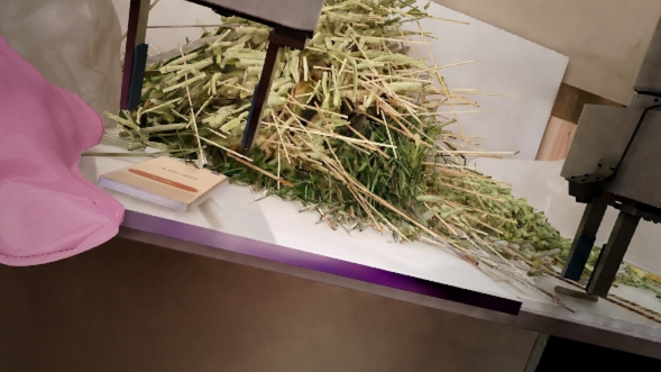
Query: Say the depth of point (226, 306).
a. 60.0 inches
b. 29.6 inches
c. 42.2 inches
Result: c.
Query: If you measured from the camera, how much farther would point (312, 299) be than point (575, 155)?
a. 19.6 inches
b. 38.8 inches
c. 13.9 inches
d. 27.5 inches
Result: a.
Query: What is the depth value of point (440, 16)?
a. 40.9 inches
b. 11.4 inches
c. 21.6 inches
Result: a.
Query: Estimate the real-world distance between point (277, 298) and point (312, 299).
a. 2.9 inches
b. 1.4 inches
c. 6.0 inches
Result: a.
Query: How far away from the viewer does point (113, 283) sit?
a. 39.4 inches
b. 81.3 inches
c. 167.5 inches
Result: a.
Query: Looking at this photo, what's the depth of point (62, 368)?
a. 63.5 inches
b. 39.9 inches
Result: b.
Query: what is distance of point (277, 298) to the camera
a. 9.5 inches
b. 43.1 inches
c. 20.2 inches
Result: b.
